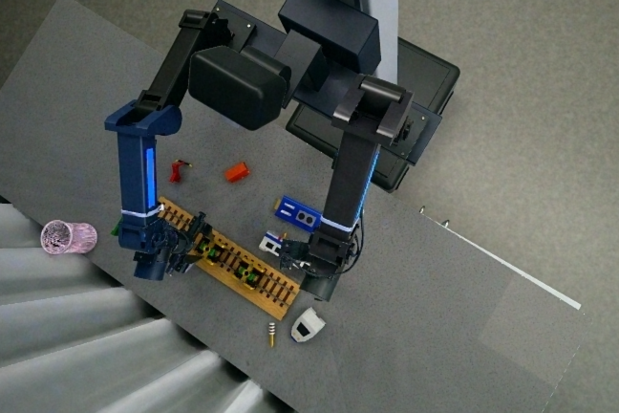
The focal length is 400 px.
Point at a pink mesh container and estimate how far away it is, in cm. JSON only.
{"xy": [88, 235], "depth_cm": 113.7}
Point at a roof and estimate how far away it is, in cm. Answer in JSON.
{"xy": [294, 207], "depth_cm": 110.0}
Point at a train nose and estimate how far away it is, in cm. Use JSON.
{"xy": [308, 324], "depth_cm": 102.9}
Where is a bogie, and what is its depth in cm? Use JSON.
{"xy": [246, 274], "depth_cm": 107.8}
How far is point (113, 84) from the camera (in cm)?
121.0
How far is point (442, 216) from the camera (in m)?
1.862
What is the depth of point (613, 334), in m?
1.739
